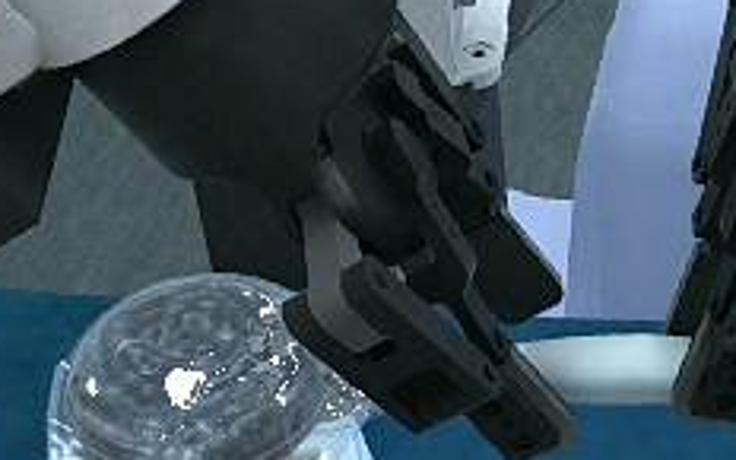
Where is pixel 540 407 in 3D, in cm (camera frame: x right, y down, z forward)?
(4.6, 4.7, 47.6)

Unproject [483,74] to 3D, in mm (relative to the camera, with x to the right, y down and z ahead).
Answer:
(63, -85, 988)

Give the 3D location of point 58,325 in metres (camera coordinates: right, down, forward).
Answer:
(-0.154, 0.047, 0.892)

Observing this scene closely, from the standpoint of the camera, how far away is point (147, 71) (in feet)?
1.338

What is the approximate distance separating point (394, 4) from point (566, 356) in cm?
13.1

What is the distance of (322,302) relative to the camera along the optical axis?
41.1cm

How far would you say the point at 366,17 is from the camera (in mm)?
421

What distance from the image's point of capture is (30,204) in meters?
0.425

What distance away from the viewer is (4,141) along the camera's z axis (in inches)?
16.88

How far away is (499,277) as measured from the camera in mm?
526

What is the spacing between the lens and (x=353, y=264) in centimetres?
41.1

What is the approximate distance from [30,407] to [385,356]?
455mm

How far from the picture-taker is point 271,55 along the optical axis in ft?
1.339

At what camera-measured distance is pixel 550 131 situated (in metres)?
2.303
